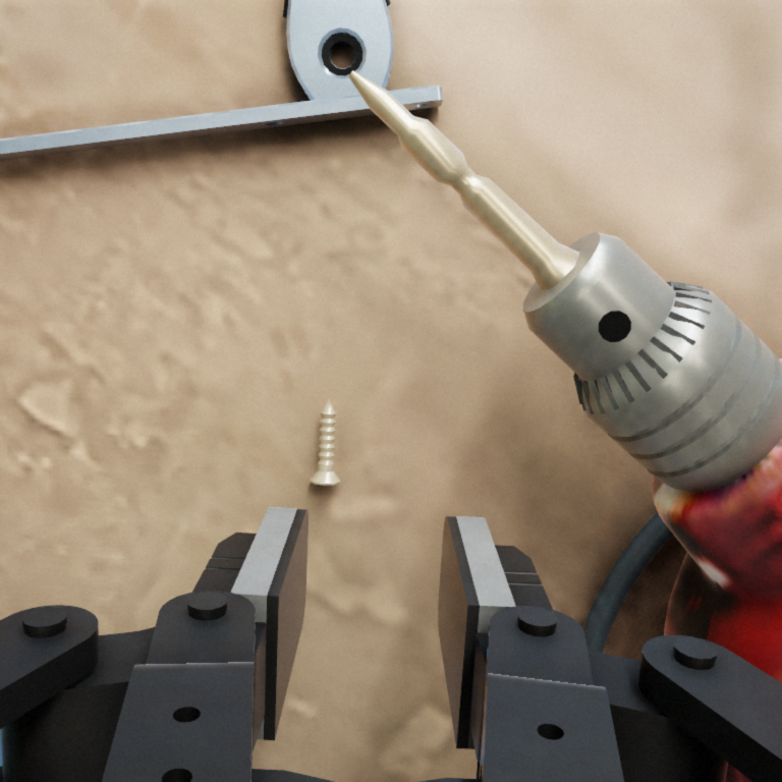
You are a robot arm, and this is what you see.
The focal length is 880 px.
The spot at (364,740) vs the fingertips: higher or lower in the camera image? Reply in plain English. In the camera image, the spot at (364,740) appears lower than the fingertips.
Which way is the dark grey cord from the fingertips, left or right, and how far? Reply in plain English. 2.2 in right, more or less.
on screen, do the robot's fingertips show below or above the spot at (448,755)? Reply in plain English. In the photo, the robot's fingertips are above the spot at (448,755).
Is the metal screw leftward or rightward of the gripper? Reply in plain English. Left!
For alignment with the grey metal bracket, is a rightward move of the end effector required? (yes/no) No.
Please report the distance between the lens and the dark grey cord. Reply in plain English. 8.0 in.
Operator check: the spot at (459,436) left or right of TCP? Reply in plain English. That's right.
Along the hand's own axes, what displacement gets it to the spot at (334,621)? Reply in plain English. It's 0.4 in left, 1.4 in down and 2.1 in forward in the gripper's frame.
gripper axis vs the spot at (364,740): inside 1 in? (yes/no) No.
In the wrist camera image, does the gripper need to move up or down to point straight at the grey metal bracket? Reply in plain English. Shift up.
